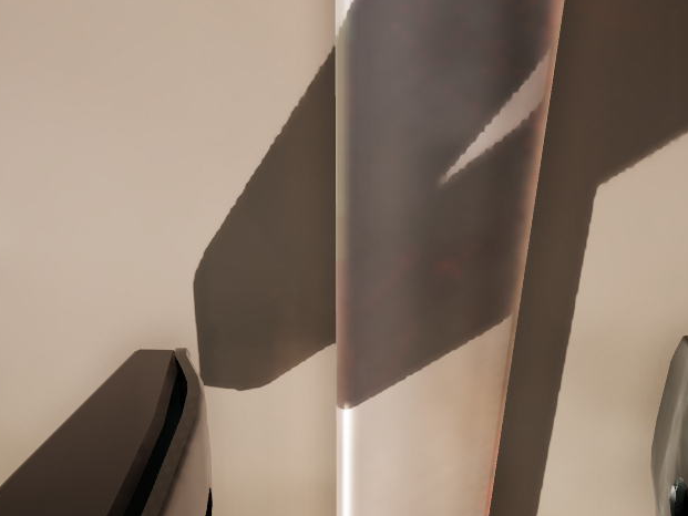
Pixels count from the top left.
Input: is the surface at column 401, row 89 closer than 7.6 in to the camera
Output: yes
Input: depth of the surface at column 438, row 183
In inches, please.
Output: 3.2 in
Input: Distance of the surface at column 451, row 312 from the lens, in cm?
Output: 8.8 cm
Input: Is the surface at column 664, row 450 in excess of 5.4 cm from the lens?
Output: yes
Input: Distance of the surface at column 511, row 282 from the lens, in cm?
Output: 8.7 cm
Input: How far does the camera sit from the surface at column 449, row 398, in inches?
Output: 3.7 in
